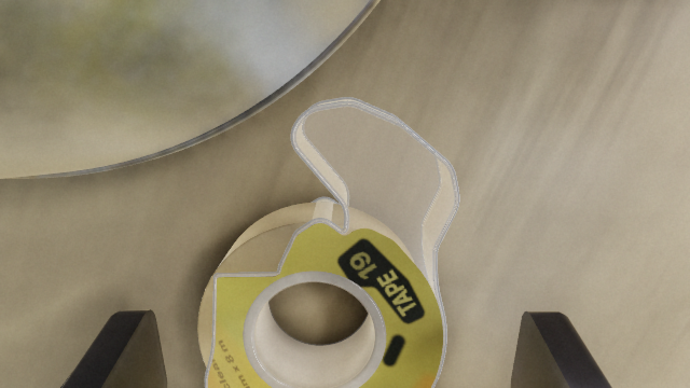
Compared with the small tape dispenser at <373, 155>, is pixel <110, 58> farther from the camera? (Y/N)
N

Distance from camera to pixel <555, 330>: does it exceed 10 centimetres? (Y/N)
N

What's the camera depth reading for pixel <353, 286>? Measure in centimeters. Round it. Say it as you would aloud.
ten centimetres

